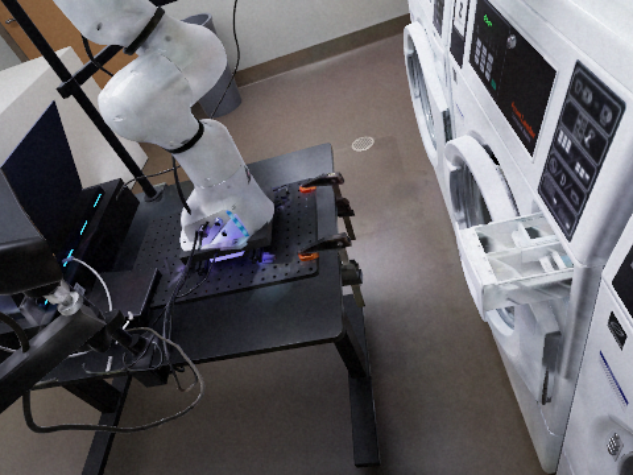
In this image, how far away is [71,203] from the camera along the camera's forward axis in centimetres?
108.0

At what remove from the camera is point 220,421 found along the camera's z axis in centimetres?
154.7

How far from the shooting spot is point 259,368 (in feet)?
5.414

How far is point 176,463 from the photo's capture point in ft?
4.880

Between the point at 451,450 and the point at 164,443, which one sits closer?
the point at 451,450

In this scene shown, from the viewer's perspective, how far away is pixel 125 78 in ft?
2.153

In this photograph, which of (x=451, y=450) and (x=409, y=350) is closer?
(x=451, y=450)

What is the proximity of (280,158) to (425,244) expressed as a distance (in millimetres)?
876

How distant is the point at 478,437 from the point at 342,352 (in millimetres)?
457

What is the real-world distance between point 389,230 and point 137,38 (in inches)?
56.23

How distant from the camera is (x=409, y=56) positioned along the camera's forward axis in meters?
1.591

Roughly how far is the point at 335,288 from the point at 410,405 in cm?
76.5

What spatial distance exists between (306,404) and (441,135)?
98.0 centimetres

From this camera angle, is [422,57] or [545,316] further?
[422,57]

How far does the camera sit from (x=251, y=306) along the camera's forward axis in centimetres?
85.5

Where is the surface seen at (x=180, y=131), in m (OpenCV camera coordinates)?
(-0.230, -0.178, 0.725)

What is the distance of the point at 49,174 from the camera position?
95.5cm

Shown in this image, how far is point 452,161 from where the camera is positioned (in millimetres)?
1074

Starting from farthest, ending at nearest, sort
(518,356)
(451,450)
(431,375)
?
(431,375)
(451,450)
(518,356)

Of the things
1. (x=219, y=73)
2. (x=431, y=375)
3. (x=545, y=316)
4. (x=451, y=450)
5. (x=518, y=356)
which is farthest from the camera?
(x=431, y=375)

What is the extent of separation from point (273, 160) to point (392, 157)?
122.6 cm

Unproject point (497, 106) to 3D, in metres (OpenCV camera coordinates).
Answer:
(0.311, -0.226, 0.761)

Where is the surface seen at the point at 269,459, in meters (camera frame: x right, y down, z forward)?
(-0.152, 0.719, 1.405)
